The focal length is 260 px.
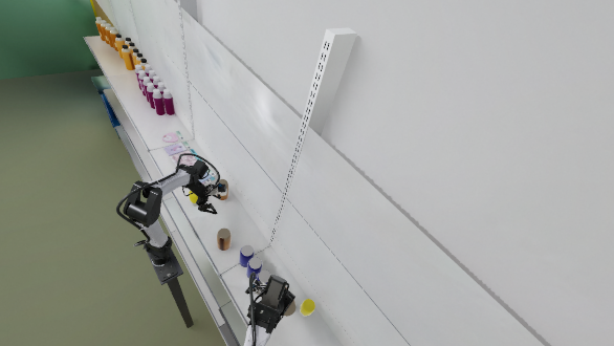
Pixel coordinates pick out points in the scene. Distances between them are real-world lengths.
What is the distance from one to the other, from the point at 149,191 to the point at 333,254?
66.4cm

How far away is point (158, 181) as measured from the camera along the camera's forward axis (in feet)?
2.830

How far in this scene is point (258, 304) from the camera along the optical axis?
0.699 metres

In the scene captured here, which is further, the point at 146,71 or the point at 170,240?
the point at 146,71

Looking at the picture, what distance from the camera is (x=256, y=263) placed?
3.598 ft

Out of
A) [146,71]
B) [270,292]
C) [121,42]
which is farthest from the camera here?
[121,42]

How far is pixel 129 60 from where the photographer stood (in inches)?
78.21

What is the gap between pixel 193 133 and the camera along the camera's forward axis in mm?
1649

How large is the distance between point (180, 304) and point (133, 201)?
1034 mm

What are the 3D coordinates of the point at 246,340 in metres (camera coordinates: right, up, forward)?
(-0.152, -0.422, 0.626)

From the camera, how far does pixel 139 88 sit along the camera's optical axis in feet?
6.230

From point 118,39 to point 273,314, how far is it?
95.09 inches

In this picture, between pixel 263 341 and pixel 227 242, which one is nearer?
pixel 263 341

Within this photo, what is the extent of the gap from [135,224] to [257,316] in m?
0.518

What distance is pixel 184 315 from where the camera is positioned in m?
1.691

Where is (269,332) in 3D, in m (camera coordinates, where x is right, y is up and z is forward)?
(-0.097, -0.417, 0.650)

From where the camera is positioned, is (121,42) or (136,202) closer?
(136,202)

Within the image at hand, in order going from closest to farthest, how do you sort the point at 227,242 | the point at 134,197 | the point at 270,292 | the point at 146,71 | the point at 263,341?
1. the point at 263,341
2. the point at 270,292
3. the point at 134,197
4. the point at 227,242
5. the point at 146,71

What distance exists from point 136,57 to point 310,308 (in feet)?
7.028

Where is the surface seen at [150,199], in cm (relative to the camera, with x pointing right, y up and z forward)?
(-51.1, -8.7, 81.6)

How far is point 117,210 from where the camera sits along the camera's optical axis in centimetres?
76.4

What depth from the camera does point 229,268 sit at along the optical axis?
1.169 metres

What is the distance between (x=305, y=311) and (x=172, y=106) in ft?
5.095
